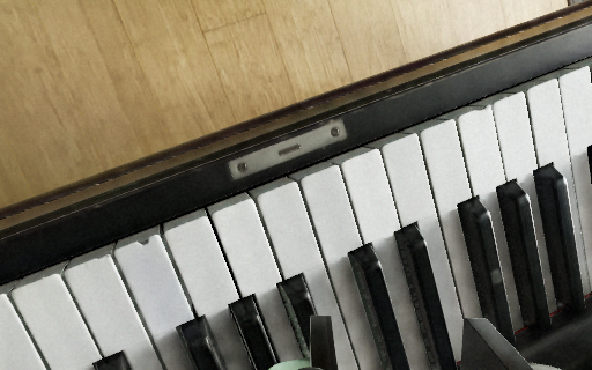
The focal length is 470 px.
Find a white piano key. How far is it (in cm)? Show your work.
Location: (197, 265)
Opposite edges: (191, 303), (234, 286)
Span in the image = sqrt((234 - 191)**2 + (303 - 286)**2) = 46 px
Real span ~ 2.2 cm
Depth = focal length * real span / span in the image = 470 * 2.2 / 46 = 22.5 cm
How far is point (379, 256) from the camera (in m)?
0.258
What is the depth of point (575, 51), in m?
0.295
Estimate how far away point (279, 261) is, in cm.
24.1
